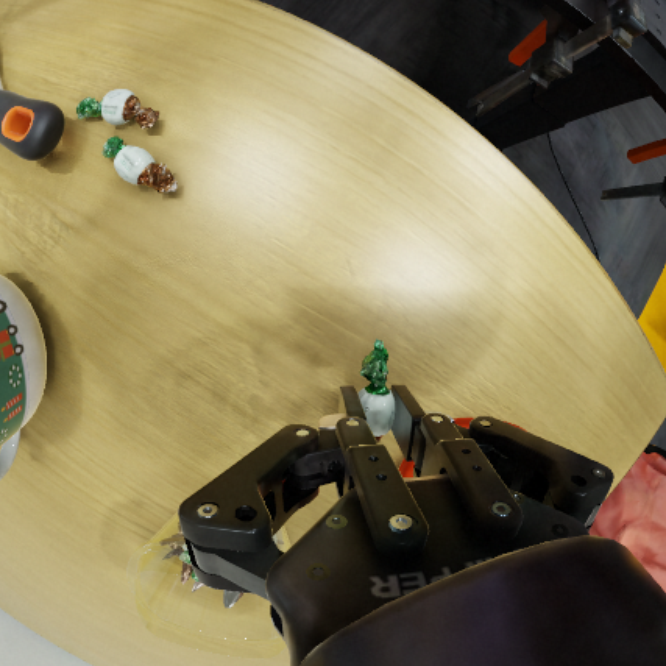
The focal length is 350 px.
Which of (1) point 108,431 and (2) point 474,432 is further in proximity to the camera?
(1) point 108,431

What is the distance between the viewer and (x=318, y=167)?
178 mm

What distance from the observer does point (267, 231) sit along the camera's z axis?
0.185m

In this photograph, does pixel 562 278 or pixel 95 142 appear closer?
pixel 95 142

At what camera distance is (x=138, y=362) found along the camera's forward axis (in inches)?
7.75

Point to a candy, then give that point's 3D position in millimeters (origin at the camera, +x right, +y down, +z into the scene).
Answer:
[375,410], at (19, 35, 157)

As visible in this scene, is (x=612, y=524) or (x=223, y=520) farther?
(x=612, y=524)

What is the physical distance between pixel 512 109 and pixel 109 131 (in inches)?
22.47

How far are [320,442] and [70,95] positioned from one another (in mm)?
260

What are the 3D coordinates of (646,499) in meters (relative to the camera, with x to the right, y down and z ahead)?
(0.458, 0.229, 0.324)

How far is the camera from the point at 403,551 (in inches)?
2.46

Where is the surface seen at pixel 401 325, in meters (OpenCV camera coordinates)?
(0.040, -0.005, 0.203)

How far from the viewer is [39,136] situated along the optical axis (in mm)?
124

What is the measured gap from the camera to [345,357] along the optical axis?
205 millimetres

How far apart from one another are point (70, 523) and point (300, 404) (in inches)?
10.14

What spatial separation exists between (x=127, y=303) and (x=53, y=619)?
0.542 metres

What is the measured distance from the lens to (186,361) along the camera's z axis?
199 mm

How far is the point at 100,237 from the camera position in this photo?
0.176 metres
